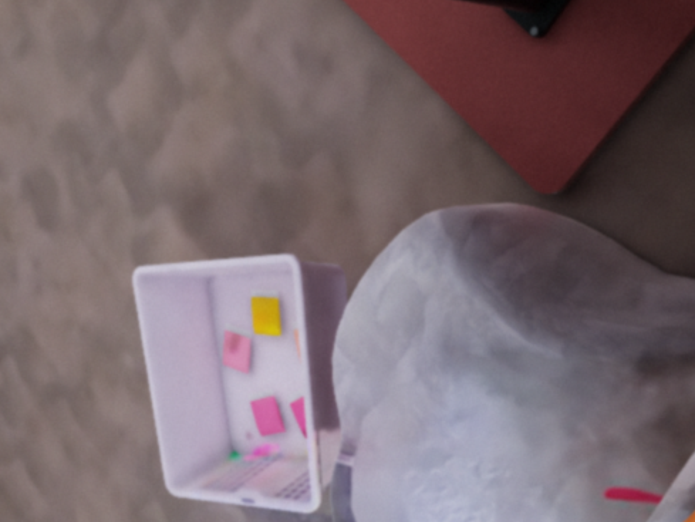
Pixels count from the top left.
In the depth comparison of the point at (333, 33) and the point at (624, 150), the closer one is the point at (624, 150).
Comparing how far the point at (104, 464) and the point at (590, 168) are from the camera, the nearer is the point at (590, 168).
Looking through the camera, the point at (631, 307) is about 96.8 cm away.
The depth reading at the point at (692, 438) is 89.2 cm.
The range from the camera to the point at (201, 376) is 142.9 cm.
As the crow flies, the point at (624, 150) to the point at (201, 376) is 68.7 cm.
